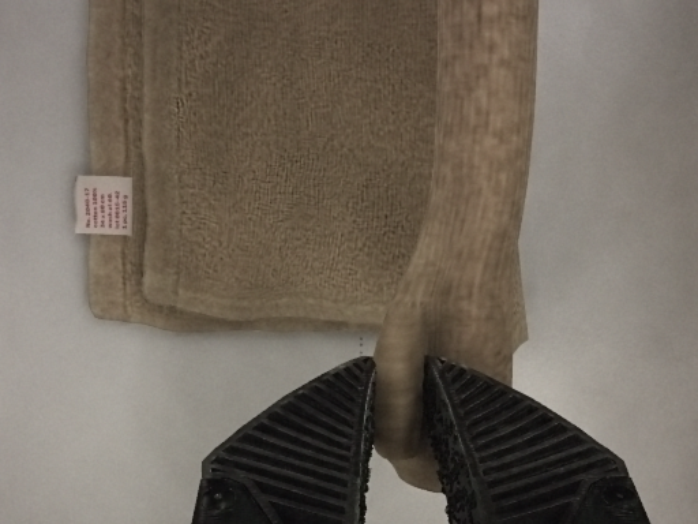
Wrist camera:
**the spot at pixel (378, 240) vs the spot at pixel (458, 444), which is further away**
The spot at pixel (378, 240).

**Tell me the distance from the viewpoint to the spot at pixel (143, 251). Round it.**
39 centimetres.

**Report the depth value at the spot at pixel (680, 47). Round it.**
40 centimetres.

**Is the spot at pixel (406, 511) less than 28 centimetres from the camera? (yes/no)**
No.

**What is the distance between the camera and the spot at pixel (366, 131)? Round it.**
37 centimetres.

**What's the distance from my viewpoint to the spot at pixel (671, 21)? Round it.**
39 centimetres.

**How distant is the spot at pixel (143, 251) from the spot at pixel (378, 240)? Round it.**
11 centimetres.

